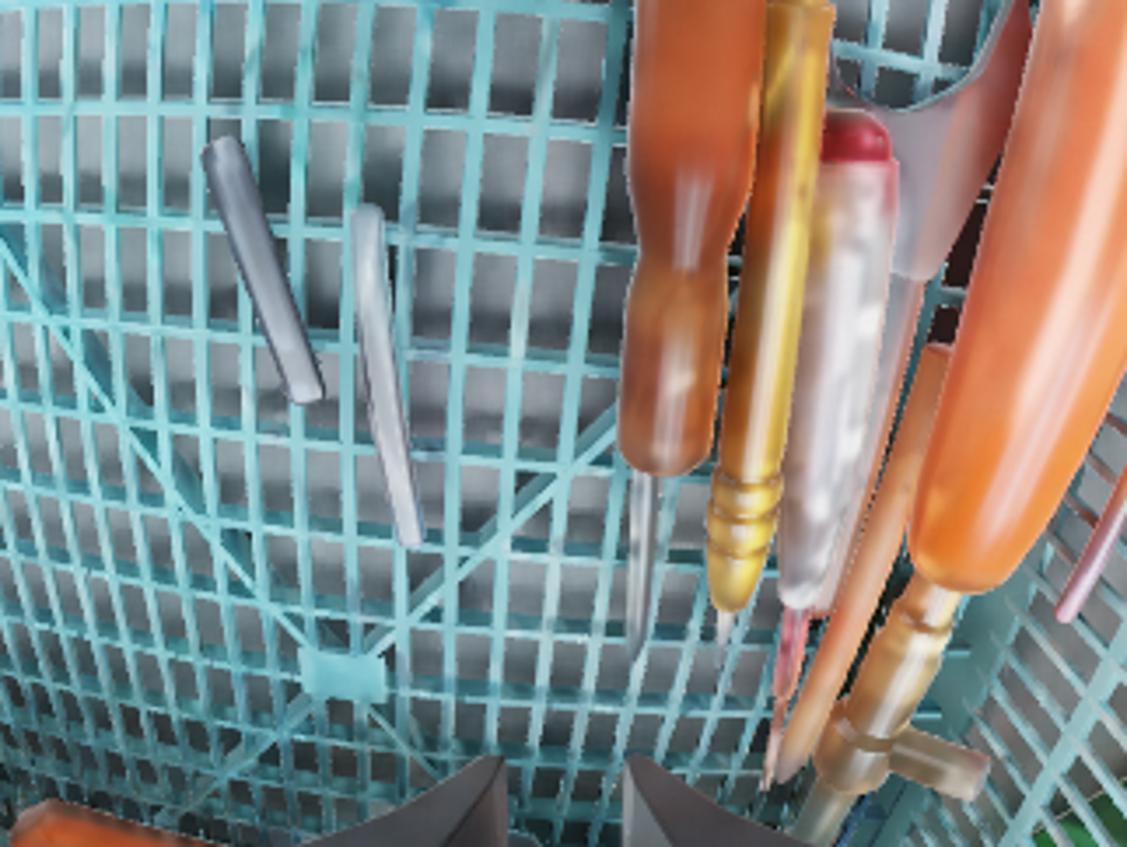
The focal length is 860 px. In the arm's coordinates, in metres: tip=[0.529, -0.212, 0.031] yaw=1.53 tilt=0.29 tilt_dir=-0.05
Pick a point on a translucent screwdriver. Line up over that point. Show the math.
Translucent screwdriver: pixel (813, 526)
Where the gripper would land: (568, 554)
Offset right in the picture ≈ 0.039 m
Offset up in the picture ≈ 0.018 m
Picture right, in the arm's axes = (cos(yaw), sin(yaw)) = (cos(1.53), sin(1.53)) = (0.041, 0.999)
Picture up, in the arm's axes = (-sin(yaw), cos(yaw)) = (-0.999, 0.041)
Move = offset right × picture right + offset up × picture up = 0.039 × (0.041, 0.999) + 0.018 × (-0.999, 0.041) = (-0.016, 0.040) m
New position = tip + move = (0.529, -0.212) + (-0.016, 0.040) = (0.513, -0.172) m
Distance to move = √((-0.016)² + 0.040²) = 0.043 m
Already lined up (within 0.02 m)? 0.043 ≥ 0.02, so no
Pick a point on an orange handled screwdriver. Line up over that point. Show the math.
Orange handled screwdriver: pixel (677, 22)
Where the gripper would land: (568, 554)
Offset right in the picture ≈ 0.014 m
Offset up in the picture ≈ 0.094 m
Picture right, in the arm's axes = (cos(yaw), sin(yaw)) = (cos(1.53), sin(1.53)) = (0.041, 0.999)
Picture up, in the arm's axes = (-sin(yaw), cos(yaw)) = (-0.999, 0.041)
Move = offset right × picture right + offset up × picture up = 0.014 × (0.041, 0.999) + 0.094 × (-0.999, 0.041) = (-0.093, 0.018) m
New position = tip + move = (0.529, -0.212) + (-0.093, 0.018) = (0.436, -0.194) m
Distance to move = √((-0.093)² + 0.018²) = 0.095 m
Already lined up (within 0.02 m)? 0.095 ≥ 0.02, so no
